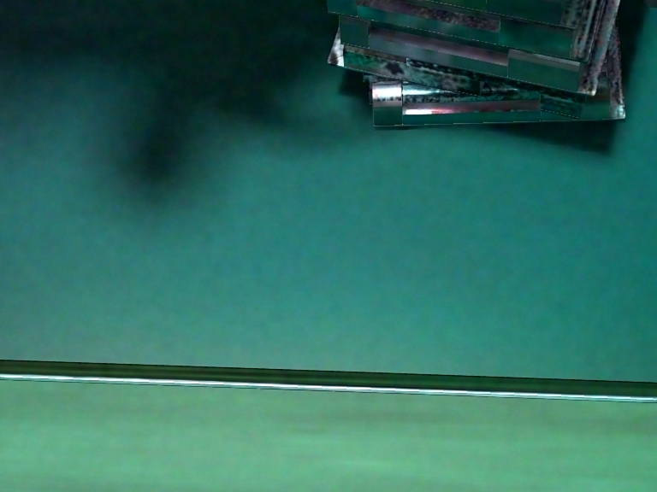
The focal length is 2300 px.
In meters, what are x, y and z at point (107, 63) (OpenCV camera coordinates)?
(-0.076, -0.063, 0.792)

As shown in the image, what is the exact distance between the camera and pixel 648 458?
71.6 centimetres

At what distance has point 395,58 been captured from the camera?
29.63 inches

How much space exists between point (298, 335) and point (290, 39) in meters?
0.114

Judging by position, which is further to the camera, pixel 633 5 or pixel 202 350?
pixel 633 5

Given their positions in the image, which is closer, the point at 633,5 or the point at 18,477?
the point at 18,477

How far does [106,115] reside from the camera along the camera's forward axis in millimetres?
782

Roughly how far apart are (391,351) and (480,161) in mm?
76

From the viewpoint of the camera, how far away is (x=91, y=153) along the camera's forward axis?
77.5 cm

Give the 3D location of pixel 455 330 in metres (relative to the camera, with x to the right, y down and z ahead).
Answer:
(0.041, 0.027, 0.738)

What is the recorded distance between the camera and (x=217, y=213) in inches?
30.00

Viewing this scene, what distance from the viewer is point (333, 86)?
2.570ft

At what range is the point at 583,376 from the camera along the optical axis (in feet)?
2.389

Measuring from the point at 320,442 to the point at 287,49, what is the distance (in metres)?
0.147

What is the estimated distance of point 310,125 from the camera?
2.547 ft

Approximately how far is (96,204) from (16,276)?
3.6cm

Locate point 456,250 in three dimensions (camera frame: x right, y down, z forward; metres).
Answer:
(0.042, 0.002, 0.751)

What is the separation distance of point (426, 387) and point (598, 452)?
0.190 feet

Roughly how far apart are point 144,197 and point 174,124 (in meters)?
0.030

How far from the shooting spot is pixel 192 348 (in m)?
0.739

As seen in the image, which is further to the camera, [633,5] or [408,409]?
[633,5]
